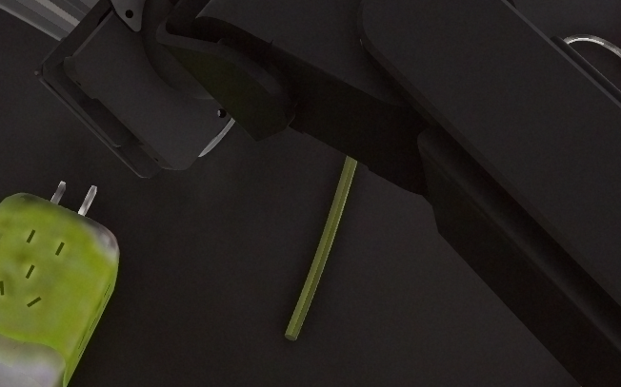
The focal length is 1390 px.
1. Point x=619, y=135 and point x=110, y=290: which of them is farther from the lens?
point x=110, y=290
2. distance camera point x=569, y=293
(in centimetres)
38.9
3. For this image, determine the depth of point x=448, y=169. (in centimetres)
41.5
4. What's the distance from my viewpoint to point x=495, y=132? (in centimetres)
40.7
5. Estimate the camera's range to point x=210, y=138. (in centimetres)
56.4
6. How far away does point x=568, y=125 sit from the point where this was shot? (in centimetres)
40.3
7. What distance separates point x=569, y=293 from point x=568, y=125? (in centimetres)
5.0
